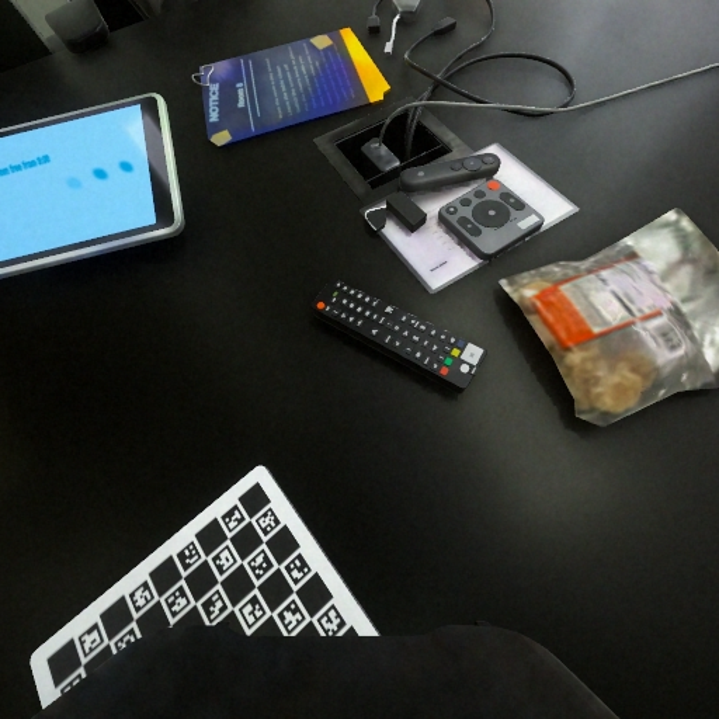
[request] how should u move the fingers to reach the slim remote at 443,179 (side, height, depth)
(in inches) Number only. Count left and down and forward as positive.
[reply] [-3.9, -11.6, 10.6]
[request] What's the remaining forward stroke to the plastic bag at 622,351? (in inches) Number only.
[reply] 5.3
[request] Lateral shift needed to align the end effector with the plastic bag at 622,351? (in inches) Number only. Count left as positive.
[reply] -7.9
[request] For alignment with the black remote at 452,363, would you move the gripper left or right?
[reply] right
